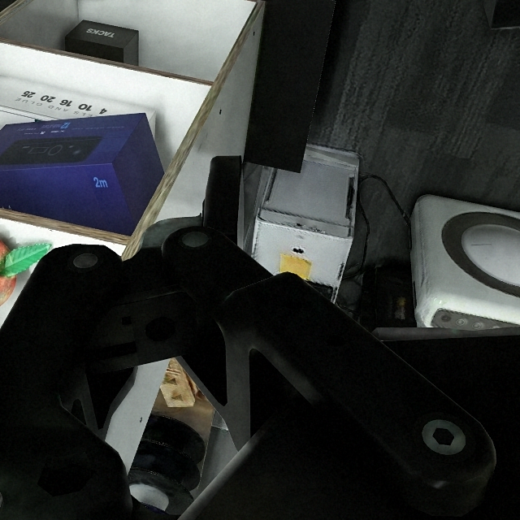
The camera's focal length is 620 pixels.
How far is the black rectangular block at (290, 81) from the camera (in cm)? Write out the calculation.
True size ≈ 10.8 cm
Edge pixels: (255, 74), (318, 87)
Size in the image = √((318 − 255)² + (87 − 74)²) = 64 px
Depth = focal length × true size ÷ size in the image = 620 × 10.8 ÷ 64 = 104.6 cm
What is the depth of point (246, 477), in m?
0.071
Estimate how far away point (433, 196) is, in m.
1.653
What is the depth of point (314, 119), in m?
1.611
